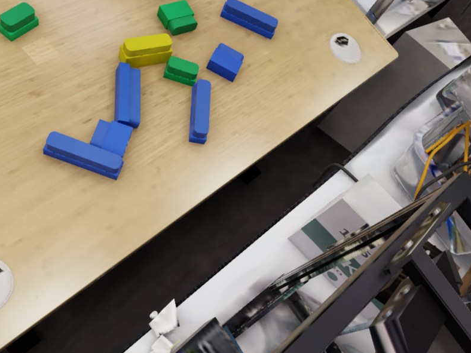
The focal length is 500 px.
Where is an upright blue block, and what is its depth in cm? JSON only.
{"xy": [201, 129], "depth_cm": 94.9}
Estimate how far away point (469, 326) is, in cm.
40.5
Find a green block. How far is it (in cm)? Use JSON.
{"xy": [183, 17], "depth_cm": 104.7}
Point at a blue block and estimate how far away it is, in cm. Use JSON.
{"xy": [232, 9], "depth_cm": 110.5}
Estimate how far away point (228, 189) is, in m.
1.82
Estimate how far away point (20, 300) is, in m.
0.75
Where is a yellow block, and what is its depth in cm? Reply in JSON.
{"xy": [142, 51], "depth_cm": 94.8}
